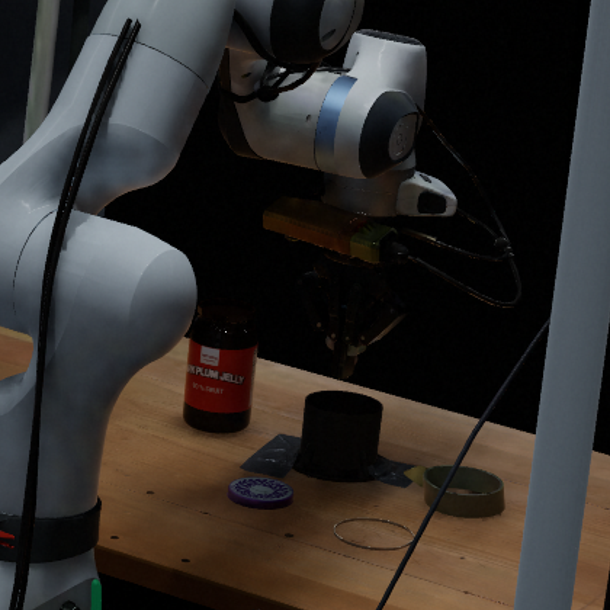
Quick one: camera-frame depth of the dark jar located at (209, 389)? 3.5 meters
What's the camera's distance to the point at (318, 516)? 3.4 meters
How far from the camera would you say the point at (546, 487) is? 1.8 meters
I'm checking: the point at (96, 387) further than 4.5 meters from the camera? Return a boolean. False
